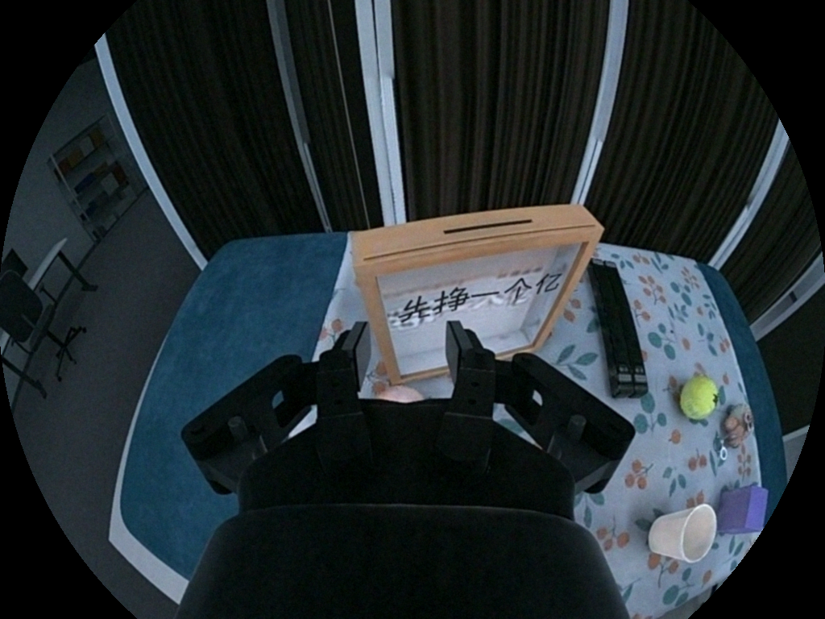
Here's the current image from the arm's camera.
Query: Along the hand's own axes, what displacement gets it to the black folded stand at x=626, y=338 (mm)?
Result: 335 right / 92 down / 180 forward
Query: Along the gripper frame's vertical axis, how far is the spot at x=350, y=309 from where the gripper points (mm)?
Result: 81 down
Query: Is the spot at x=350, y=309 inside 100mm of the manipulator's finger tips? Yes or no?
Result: No.
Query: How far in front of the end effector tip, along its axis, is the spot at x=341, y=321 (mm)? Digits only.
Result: 274
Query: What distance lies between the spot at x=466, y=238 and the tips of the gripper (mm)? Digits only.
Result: 96
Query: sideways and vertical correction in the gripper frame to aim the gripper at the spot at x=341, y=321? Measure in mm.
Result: 108 left / 94 down
